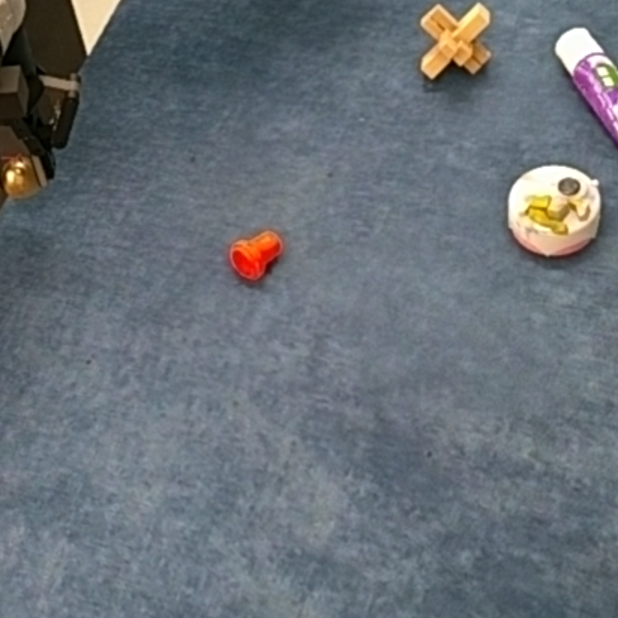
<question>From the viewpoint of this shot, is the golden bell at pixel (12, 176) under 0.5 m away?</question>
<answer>no</answer>
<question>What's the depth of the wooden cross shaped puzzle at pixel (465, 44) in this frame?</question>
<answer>1.32 m</answer>
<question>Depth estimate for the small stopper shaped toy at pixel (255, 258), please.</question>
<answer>1.23 m</answer>
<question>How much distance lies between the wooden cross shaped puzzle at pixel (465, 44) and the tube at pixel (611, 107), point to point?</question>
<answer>0.13 m</answer>
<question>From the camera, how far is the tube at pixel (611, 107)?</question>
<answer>1.29 m</answer>
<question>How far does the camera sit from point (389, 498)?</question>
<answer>1.12 m</answer>
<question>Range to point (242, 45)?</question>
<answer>1.40 m</answer>
